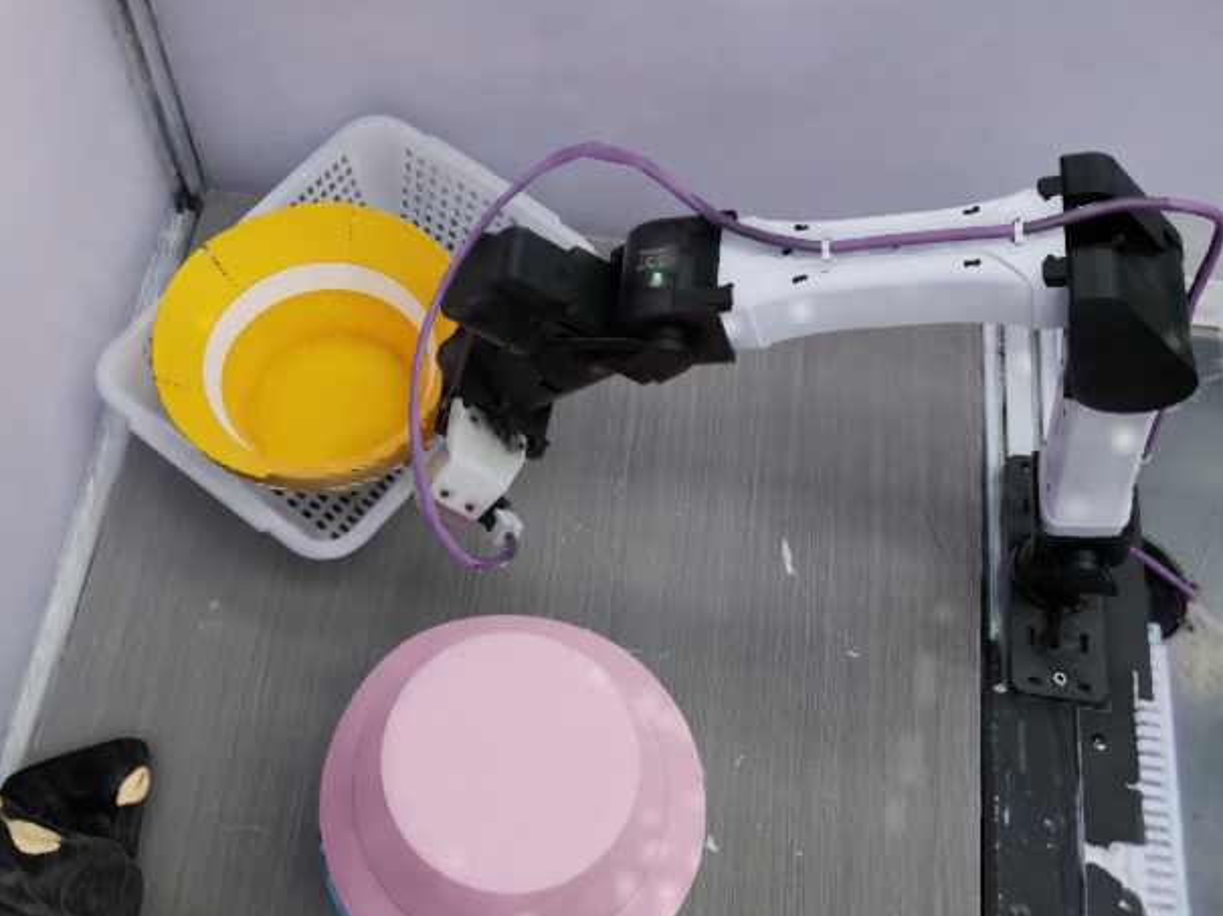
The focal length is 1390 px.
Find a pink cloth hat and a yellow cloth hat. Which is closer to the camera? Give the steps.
Pink cloth hat: at (534, 743), depth ~ 74.9 cm
Yellow cloth hat: at (259, 354), depth ~ 115.1 cm
Depths: 74.9 < 115.1
Closer: pink cloth hat
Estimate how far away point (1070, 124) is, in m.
1.10
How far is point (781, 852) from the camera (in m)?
1.00
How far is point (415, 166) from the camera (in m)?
1.19
